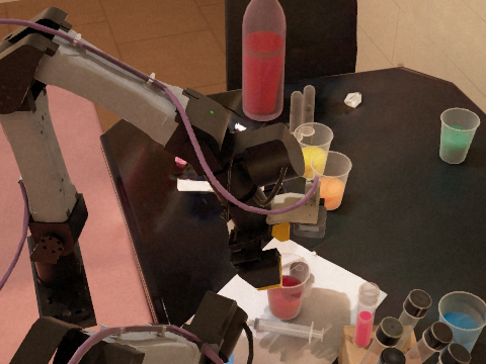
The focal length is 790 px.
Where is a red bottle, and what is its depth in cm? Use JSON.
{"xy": [260, 87], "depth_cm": 151.2}
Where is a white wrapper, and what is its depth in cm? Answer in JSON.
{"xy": [188, 186], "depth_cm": 141.8}
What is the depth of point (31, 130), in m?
1.019
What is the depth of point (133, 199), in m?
1.399
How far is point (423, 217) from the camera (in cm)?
136.1
